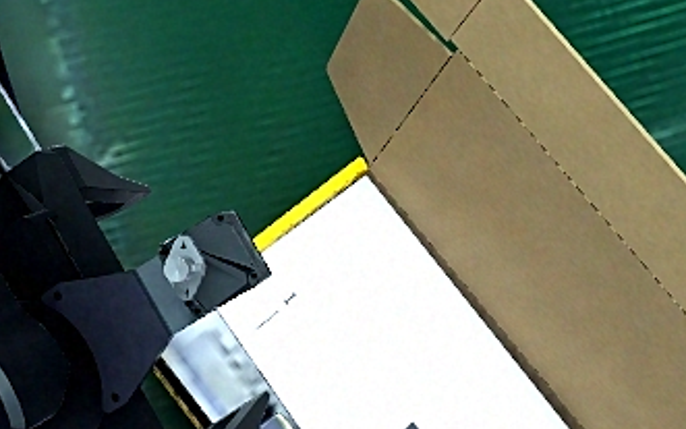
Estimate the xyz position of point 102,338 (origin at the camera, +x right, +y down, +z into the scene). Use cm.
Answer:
(-8.2, 4.2, 38.5)

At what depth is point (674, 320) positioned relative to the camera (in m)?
0.423

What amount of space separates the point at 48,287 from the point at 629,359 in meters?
0.235

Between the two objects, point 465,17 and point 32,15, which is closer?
point 465,17

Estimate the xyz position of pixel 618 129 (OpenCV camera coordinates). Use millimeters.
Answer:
(93, -29, 383)

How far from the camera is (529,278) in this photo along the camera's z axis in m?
0.496

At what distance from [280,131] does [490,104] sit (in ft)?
0.666

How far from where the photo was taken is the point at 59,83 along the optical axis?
603mm

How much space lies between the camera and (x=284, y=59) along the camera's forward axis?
0.622 m

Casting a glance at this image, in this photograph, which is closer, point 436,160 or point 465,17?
point 465,17

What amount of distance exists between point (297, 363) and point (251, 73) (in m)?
0.168

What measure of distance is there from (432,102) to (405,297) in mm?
125

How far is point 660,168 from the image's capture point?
379mm

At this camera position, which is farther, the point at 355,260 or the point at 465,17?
the point at 355,260

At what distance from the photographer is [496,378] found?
0.554 meters

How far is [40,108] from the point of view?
59.9 cm

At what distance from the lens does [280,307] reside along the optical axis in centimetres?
54.8

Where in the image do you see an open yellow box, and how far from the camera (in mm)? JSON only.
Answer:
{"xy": [635, 251], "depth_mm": 415}
